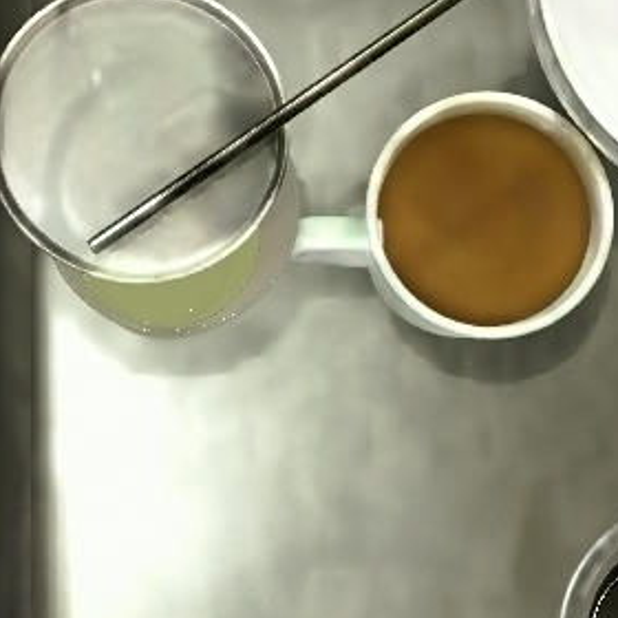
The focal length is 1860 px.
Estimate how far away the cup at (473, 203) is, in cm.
66.2
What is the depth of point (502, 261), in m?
0.673
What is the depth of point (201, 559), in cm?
71.2
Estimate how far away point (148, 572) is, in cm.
71.1
